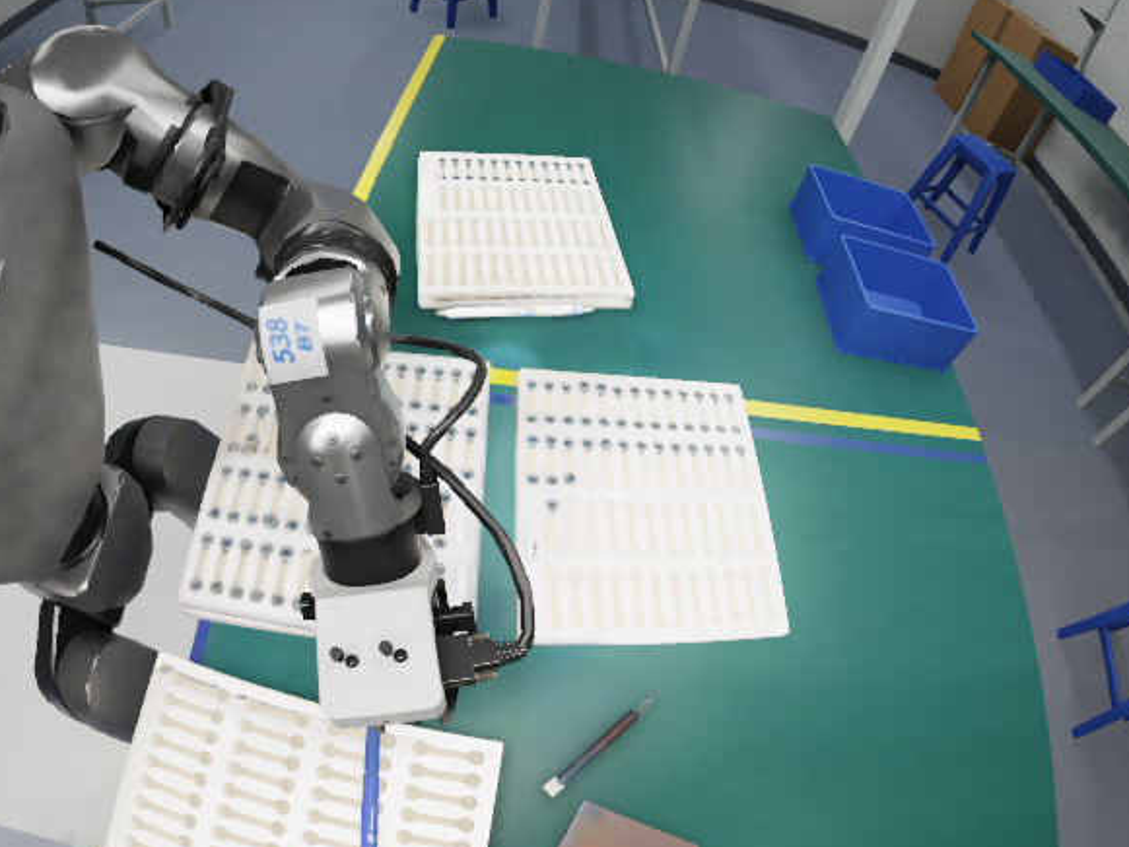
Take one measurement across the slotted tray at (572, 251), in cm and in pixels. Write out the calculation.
True size ~ 21.1 cm
Opposite edges: (419, 224), (611, 225)
Size in the image = sqrt((611 - 419)**2 + (225 - 224)**2) = 192 px
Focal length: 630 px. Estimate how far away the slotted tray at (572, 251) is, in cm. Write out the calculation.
Depth = focal length * true size / size in the image = 630 * 21.1 / 192 = 69.2 cm
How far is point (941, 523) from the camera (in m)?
0.521
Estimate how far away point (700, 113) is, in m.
0.944
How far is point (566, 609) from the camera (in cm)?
42.8
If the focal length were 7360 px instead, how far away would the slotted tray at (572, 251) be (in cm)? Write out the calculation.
Depth = focal length * true size / size in the image = 7360 * 21.1 / 192 = 808.8 cm
